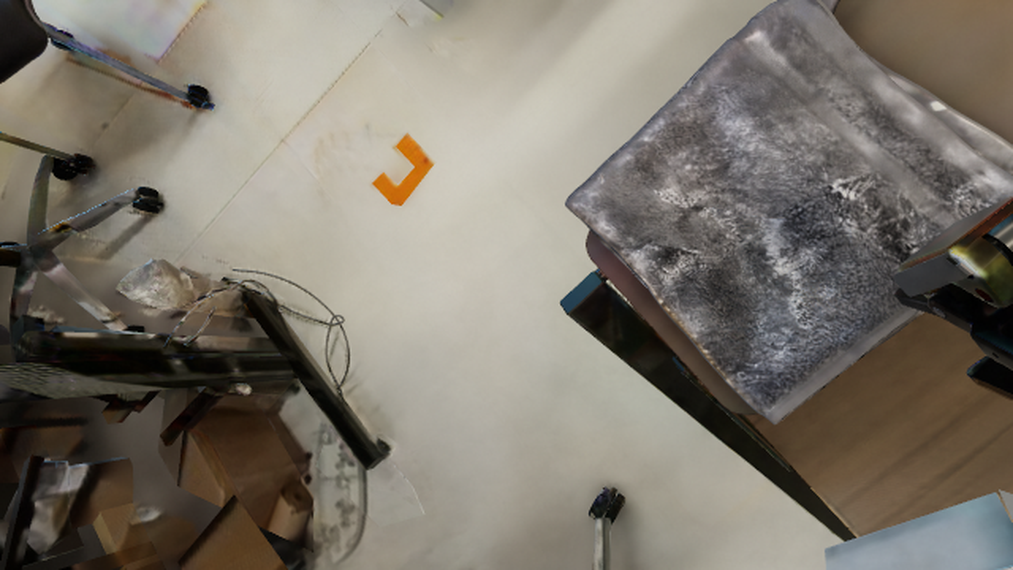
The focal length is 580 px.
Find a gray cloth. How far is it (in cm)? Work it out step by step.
Location: (789, 285)
Endpoints: (675, 324), (917, 85)
Apparent size = sqrt((917 - 675)**2 + (324 - 85)**2) = 340 px
Actual size ~ 17.9 cm
Distance = focal length * actual size / apparent size = 580 * 17.9 / 340 = 30.5 cm
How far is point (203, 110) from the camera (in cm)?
167.0
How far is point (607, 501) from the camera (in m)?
1.091
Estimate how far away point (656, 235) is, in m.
0.331
